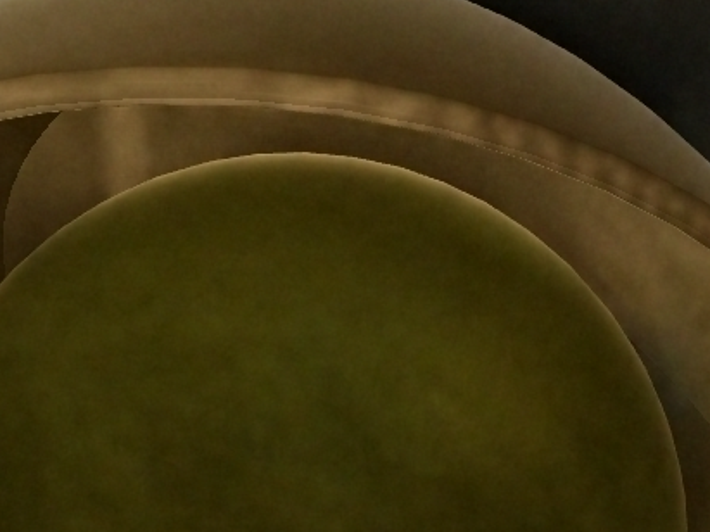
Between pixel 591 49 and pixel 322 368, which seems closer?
pixel 322 368

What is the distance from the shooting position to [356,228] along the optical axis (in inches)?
2.82

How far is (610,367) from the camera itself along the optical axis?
0.248 feet

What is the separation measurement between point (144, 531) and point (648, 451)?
0.040 m

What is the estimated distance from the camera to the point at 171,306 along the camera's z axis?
6.7 cm

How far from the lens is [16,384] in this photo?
7.0cm

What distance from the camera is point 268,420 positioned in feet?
0.208

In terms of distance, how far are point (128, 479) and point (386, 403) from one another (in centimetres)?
1.8

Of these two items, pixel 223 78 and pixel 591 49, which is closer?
pixel 223 78

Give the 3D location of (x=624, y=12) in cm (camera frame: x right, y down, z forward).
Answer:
(3.0, -2.8, 10.3)

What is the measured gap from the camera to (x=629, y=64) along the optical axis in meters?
0.106

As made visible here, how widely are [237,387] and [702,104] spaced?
7.2 centimetres

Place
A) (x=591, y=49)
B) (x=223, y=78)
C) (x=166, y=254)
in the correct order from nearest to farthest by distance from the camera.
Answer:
(x=223, y=78) < (x=166, y=254) < (x=591, y=49)

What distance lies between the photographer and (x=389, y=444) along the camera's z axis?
6.4cm

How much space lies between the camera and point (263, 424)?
6.3 centimetres

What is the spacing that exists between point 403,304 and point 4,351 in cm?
3.1

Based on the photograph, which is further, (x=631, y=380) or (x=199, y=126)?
(x=199, y=126)

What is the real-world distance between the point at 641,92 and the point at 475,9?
0.167 feet

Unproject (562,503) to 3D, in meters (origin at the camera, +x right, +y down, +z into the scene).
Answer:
(0.015, 0.017, 0.067)

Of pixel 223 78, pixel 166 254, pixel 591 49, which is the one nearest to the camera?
pixel 223 78

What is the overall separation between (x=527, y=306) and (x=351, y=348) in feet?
0.051

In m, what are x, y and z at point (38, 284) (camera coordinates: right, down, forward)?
(-0.025, 0.001, 0.075)

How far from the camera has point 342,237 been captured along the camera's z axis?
0.071m
